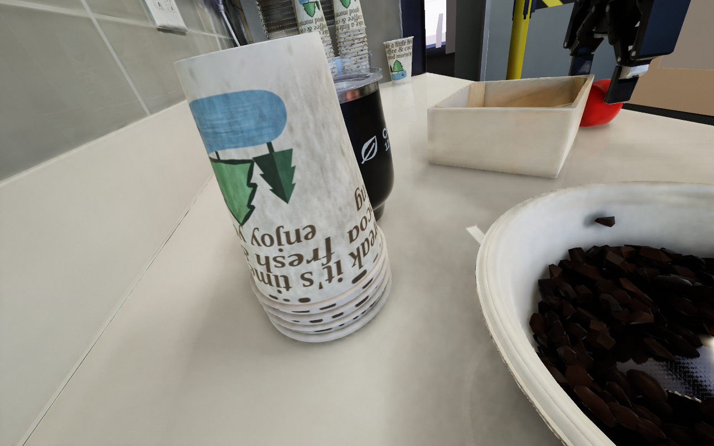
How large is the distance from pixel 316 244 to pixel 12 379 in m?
0.185

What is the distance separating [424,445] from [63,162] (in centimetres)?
29.9

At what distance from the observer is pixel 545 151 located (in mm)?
248

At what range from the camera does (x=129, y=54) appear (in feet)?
1.048

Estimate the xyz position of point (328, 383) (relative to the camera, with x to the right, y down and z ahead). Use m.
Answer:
(-0.015, 0.082, 0.137)

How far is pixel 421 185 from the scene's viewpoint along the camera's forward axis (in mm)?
288

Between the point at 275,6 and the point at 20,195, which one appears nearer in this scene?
the point at 20,195

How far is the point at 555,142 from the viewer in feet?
0.785

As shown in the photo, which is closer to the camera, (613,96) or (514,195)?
(514,195)

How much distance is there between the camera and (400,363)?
13.9cm

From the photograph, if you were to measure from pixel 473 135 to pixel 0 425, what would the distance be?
389mm

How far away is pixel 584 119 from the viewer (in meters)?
0.329

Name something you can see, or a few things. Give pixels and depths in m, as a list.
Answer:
- upright paper cup [399,54]: 0.785 m
- cream open box [503,140]: 0.264 m

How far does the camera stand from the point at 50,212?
0.605ft

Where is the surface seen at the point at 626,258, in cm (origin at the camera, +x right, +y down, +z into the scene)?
(13.3, 1.8, 13.2)

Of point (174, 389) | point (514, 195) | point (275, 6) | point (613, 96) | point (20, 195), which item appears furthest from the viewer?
point (275, 6)

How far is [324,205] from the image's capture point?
120 millimetres

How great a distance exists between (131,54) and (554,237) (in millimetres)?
469
